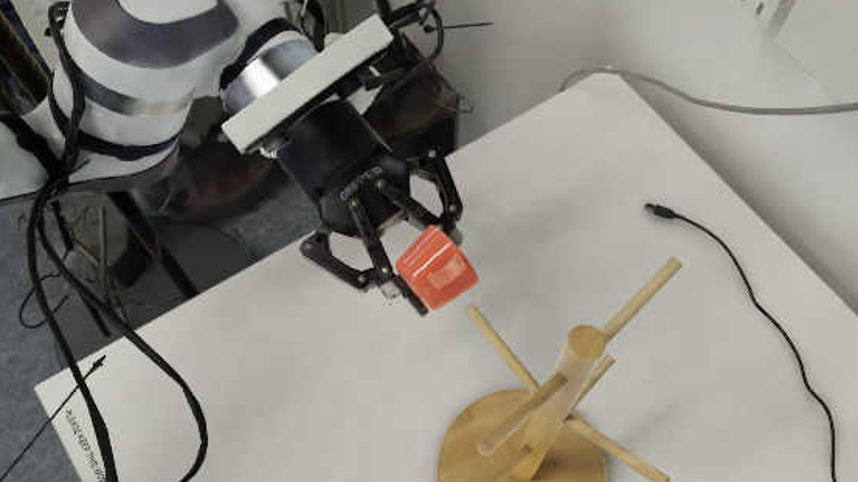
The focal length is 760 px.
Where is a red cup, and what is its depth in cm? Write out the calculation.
Location: (453, 276)
Opposite edges: (414, 243), (457, 296)
Span in pixels = sqrt((457 - 414)^2 + (296 - 243)^2) = 68 px
Real span: about 5.1 cm
Depth = focal length * real span / span in pixels = 760 * 5.1 / 68 = 57.0 cm
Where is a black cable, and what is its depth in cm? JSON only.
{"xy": [649, 205], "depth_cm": 89.5}
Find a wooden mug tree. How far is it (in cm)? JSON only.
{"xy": [550, 475], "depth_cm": 74.1}
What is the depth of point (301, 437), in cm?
75.7
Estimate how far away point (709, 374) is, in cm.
81.3
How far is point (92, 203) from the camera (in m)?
1.539
